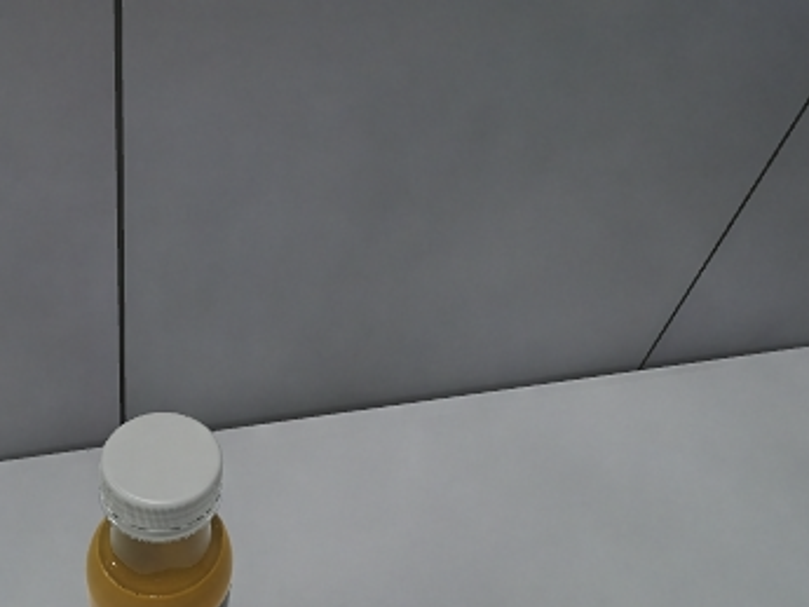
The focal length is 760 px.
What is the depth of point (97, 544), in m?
0.265
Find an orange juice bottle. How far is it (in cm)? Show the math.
Position in the image: (137, 589)
Edge pixels: (86, 580), (231, 580)
Size in the image = 231 - 86 = 145 px
Real size ≈ 5.0 cm
Distance = focal length * real size / size in the image = 760 * 5.0 / 145 = 26.2 cm
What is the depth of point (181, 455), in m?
0.239
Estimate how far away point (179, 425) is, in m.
0.248
